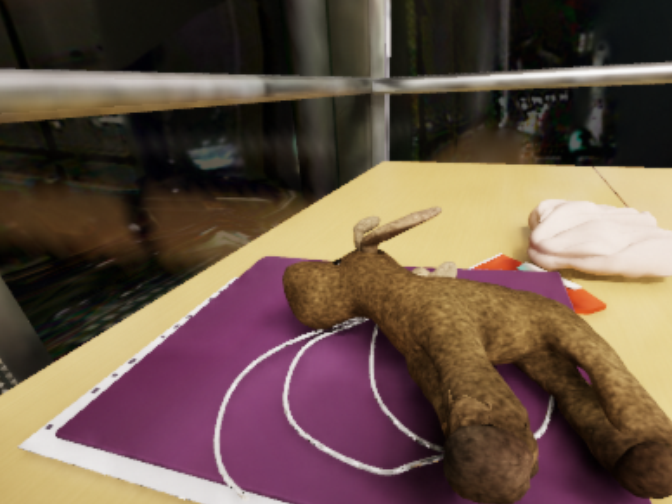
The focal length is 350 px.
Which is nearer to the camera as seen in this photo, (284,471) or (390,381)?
(284,471)

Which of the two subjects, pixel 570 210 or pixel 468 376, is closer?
pixel 468 376

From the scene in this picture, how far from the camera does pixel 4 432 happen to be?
0.206 meters

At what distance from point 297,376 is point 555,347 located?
5.80 inches

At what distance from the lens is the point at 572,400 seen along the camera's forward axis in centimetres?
15.6

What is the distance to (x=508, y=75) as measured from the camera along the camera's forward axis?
80.5 centimetres

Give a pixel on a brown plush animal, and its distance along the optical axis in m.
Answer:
[489,442], 0.107 m

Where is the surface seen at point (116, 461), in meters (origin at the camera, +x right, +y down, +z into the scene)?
(-0.108, 0.107, 0.174)

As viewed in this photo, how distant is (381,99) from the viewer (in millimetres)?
994

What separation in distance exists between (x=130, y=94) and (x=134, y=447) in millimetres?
335

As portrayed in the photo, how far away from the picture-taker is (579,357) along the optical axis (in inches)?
6.25

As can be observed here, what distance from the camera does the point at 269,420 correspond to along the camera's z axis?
0.606 ft

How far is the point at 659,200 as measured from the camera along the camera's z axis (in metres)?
0.508

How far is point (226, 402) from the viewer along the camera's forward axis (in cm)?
19.6

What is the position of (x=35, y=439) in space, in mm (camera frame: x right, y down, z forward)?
(-161, 104, 192)

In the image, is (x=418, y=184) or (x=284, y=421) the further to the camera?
(x=418, y=184)

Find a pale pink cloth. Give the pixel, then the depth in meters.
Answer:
(553, 232), 0.333 meters

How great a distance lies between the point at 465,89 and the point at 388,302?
812 mm

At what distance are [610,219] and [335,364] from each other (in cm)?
32.7
